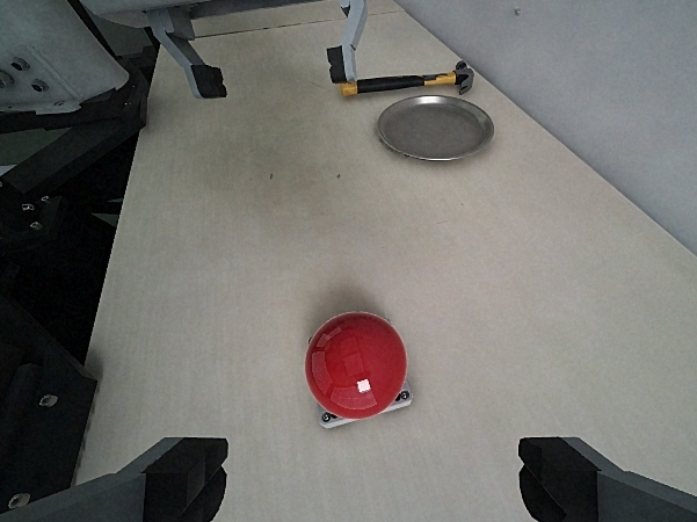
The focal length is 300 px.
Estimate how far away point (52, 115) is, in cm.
48.9
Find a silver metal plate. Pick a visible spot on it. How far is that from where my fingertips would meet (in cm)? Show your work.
Where the fingertips would meet: pixel (375, 461), depth ≈ 8.0 cm
Silver metal plate: pixel (406, 127), depth ≈ 54.3 cm
Forward = object depth − fingertip depth = 54.3 − 8.0 = 46.3 cm
Right of the fingertips ≈ 4.6 cm
Down from the fingertips ≈ -30.0 cm
Straight-line distance = √(forward² + right² + down²) = √(46.3² + 4.6² + (-30.0)²) = 55.4 cm
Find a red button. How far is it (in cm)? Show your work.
Position in the image: (336, 375)
Edges: (342, 313), (369, 417)
Size in pixels = √((369 − 342)² + (417 − 313)²) = 107 px
Actual size ≈ 8.7 cm
Depth = focal length × actual size / size in pixels = 300 × 8.7 / 107 = 24.4 cm
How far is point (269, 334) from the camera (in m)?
0.32
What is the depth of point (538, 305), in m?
0.33
